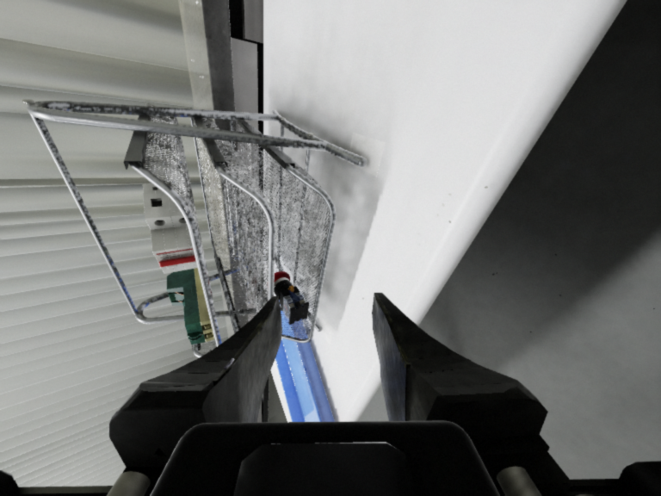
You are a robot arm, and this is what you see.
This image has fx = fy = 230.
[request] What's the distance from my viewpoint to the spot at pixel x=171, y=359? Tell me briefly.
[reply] The spot at pixel x=171, y=359 sits about 158.5 cm away.
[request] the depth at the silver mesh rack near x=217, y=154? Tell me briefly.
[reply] Roughly 20.4 cm from the viewpoint.
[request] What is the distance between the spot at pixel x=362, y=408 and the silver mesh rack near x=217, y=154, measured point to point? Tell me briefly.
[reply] About 37.9 cm.
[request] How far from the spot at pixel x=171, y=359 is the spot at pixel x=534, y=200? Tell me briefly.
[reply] Close to 214.2 cm.
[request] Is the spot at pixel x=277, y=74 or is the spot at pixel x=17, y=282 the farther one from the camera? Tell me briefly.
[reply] Looks like the spot at pixel x=17, y=282.
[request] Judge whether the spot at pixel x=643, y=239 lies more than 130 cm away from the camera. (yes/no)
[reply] No
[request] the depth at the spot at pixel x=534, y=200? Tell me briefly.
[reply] It's 73.8 cm away.
